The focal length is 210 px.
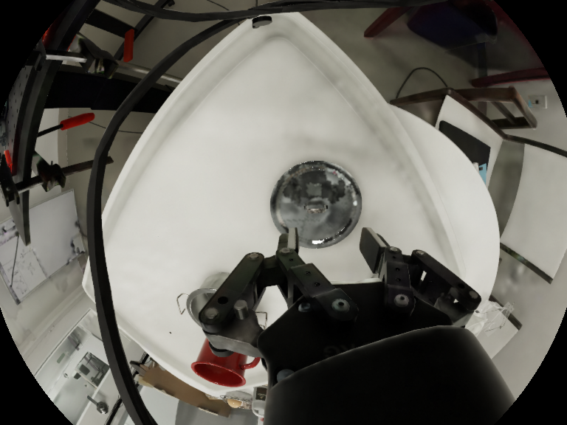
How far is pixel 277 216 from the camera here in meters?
0.227

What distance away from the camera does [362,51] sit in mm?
712

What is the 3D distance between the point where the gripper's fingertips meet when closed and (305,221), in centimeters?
6.2

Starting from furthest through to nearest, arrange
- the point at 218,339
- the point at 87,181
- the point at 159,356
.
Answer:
the point at 87,181 > the point at 159,356 > the point at 218,339

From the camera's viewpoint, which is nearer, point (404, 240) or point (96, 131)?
point (404, 240)

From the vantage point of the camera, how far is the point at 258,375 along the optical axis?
35.7cm

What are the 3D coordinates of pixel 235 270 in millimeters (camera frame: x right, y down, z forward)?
(-25, 30, 101)

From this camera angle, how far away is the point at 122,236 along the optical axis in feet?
0.856

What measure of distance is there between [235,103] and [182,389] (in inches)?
43.80

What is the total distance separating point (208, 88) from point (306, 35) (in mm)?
116

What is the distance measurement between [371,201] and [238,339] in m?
0.200

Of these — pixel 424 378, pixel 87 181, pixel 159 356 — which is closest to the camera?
pixel 424 378

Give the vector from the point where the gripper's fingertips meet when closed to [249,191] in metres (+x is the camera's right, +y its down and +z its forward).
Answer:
(-0.075, -0.043, 0.055)

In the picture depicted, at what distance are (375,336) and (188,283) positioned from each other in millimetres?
288

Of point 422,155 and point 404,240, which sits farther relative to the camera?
point 404,240

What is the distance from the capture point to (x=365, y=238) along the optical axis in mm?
153

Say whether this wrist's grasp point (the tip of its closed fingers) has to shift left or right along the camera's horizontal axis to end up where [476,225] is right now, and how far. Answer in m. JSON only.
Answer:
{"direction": "right", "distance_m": 0.263}

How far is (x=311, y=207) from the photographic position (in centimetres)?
22.2

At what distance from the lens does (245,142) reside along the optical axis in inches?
8.09

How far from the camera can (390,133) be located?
0.174 m

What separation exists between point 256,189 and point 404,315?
7.42 inches

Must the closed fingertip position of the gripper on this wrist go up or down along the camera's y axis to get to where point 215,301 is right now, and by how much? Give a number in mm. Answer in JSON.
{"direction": "down", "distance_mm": 18}

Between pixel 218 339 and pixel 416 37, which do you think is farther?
pixel 416 37

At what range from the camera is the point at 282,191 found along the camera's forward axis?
0.719ft

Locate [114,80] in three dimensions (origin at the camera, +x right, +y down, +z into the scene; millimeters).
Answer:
(-313, -245, 232)

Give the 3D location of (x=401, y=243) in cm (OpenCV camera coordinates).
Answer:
(15.1, 4.0, 23.3)

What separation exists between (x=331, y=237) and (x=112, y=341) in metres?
0.225
